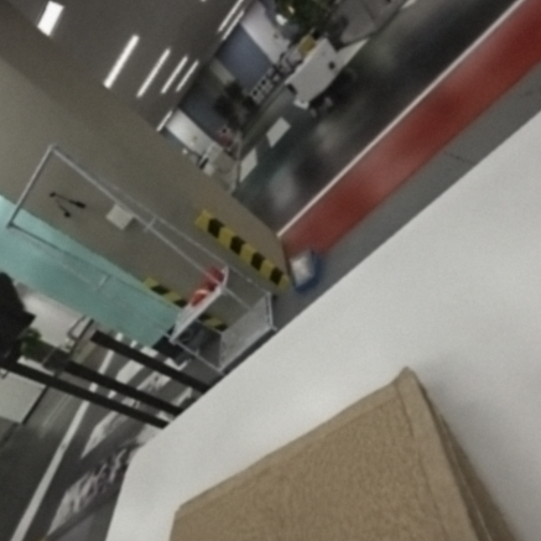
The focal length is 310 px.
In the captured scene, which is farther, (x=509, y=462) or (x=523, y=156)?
(x=523, y=156)

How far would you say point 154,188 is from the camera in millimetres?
1876

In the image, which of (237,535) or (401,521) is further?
(237,535)

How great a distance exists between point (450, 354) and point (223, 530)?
0.295 meters

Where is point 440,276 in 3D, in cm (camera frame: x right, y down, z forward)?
(18.9, 0.8, 33.4)

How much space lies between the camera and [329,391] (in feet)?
1.163

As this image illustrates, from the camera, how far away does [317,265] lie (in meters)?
2.053

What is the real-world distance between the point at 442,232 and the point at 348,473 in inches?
11.38

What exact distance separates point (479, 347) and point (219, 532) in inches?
12.75

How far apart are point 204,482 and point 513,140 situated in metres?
0.605

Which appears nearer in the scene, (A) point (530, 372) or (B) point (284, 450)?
(A) point (530, 372)

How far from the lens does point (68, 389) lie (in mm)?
1617

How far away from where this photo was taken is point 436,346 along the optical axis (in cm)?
28.9

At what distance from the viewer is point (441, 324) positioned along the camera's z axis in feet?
0.980

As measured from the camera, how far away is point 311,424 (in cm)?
34.7

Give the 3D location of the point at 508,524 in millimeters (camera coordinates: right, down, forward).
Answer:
(149, 159, 181)

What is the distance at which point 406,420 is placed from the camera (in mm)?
223
